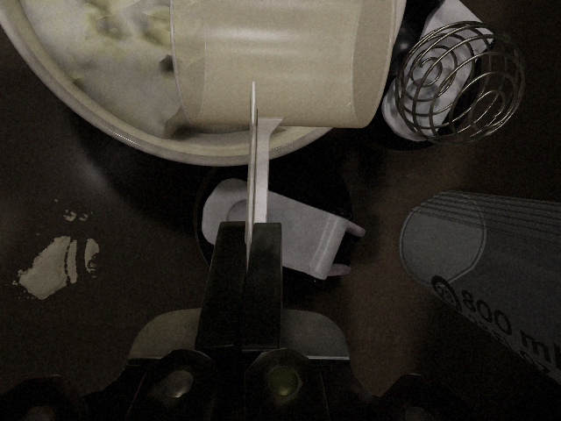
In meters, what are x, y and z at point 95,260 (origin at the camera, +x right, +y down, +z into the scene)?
(-0.107, 0.029, 0.215)

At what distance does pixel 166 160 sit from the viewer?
0.704ft

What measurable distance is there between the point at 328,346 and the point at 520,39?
0.283 metres

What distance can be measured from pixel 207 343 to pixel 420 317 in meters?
0.248

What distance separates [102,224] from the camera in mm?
212

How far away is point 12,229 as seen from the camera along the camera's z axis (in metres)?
0.202

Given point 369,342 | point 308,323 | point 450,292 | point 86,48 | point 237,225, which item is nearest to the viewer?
point 308,323

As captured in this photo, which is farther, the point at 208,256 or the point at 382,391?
the point at 382,391

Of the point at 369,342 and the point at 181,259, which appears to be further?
the point at 369,342

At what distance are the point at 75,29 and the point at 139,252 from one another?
122 millimetres

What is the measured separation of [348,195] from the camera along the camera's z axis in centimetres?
22.1

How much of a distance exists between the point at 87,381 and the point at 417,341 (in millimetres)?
227

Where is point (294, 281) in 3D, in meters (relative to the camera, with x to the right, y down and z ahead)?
(0.008, 0.041, 0.214)

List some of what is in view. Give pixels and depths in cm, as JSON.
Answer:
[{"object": "white bowl", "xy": [16, 32], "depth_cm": 13.0}, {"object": "silver wire ball", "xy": [515, 48], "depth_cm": 14.9}]

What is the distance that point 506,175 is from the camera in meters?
0.271

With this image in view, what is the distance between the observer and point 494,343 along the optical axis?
0.295 metres

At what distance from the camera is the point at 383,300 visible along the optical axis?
0.265 m

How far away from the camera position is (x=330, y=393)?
0.058m
